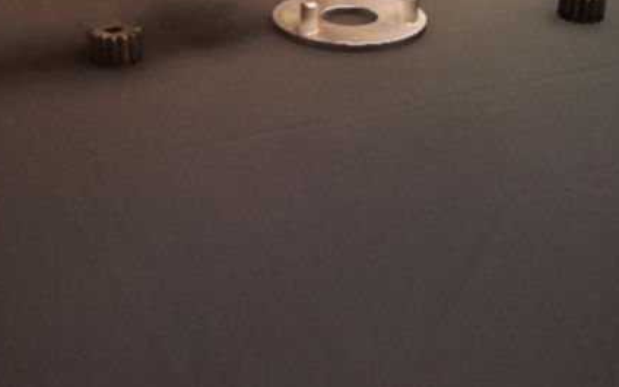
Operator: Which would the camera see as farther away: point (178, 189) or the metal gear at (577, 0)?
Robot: metal gear at (577, 0)
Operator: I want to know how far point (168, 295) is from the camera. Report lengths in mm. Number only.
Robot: 584
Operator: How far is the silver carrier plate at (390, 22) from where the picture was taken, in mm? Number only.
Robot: 941
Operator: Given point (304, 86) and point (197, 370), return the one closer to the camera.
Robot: point (197, 370)
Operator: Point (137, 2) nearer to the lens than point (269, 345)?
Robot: no
